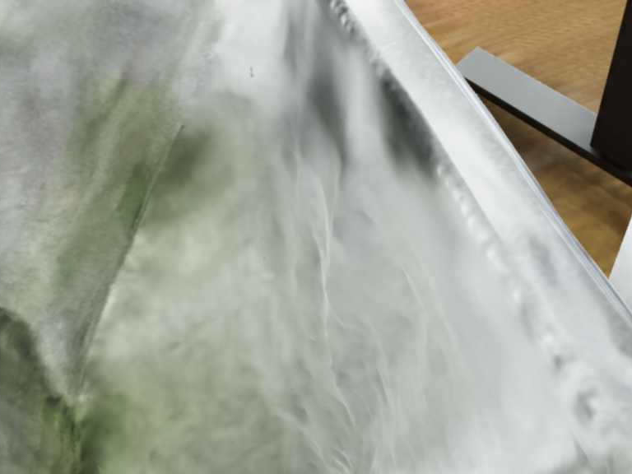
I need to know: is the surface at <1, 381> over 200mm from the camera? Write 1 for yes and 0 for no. 1
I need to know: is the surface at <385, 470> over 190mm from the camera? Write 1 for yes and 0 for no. 1
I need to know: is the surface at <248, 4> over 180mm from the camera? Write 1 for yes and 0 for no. 1
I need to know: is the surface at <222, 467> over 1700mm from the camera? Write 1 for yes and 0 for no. 0
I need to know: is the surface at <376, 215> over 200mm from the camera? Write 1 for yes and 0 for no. 1
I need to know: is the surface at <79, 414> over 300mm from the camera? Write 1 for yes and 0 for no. 1
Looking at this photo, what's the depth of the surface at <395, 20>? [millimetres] 301
